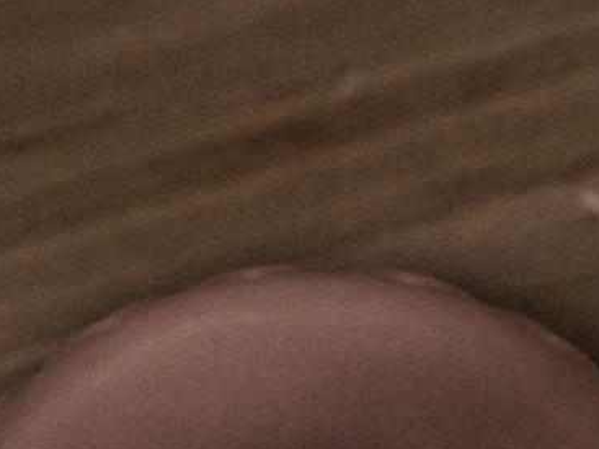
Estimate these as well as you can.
- farther of the spot at pixel [80, 165] and the spot at pixel [64, 417]: the spot at pixel [80, 165]
- the spot at pixel [64, 417] to the spot at pixel [524, 296] straight line: 2.0 in
- camera depth of the spot at pixel [219, 141]: 7.9 in
- depth reading for the spot at pixel [237, 190]: 7.8 in
- the spot at pixel [301, 379] depth value: 6.7 in
- the spot at pixel [219, 141] / the spot at pixel [301, 379] distance: 1.5 in
- depth of the spot at pixel [524, 296]: 7.5 in
- the spot at pixel [147, 273] depth estimate: 7.6 in
